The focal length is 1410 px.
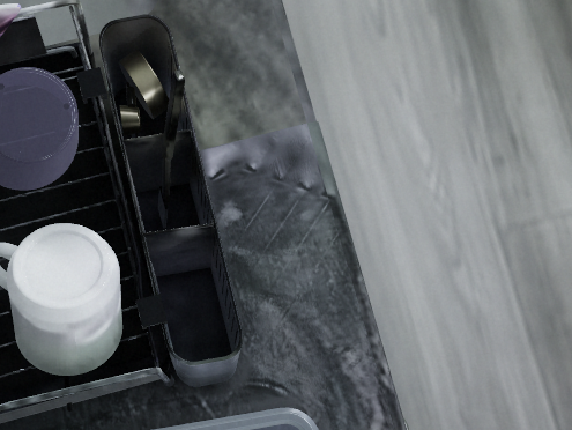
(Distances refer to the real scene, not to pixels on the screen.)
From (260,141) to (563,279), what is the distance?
3.284 ft

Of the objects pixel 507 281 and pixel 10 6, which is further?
pixel 507 281

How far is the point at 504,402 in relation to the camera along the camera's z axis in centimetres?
203.4

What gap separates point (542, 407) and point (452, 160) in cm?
38.3

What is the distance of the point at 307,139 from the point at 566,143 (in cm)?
100.9

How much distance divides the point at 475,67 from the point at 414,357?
1.467 ft

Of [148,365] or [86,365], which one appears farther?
[148,365]

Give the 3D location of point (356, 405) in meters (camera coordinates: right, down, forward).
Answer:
(0.057, 0.155, 1.147)

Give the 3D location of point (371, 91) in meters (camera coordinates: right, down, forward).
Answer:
(0.128, -0.184, 2.104)

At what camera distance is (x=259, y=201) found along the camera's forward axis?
1.172 meters

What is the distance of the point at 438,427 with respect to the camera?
2.022m

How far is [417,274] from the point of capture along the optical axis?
81.07 inches

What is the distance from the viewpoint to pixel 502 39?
213.2 cm

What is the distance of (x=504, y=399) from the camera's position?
2.035 m

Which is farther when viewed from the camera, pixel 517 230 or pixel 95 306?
pixel 517 230

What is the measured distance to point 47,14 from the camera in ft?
4.381

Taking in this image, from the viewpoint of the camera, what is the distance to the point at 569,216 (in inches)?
82.29
